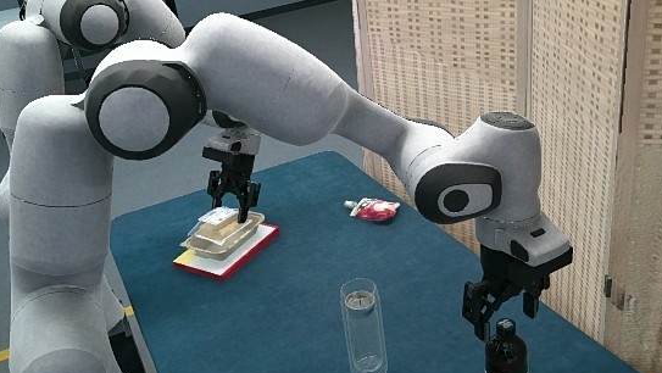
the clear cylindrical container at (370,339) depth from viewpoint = 113.2 centimeters
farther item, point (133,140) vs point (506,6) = point (506,6)
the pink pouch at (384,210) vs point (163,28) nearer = point (163,28)
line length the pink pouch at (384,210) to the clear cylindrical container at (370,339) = 54.6 centimeters
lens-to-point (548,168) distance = 142.6 centimeters
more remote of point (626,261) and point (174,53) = point (626,261)
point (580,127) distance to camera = 119.4 centimeters
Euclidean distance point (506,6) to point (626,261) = 63.4 centimeters
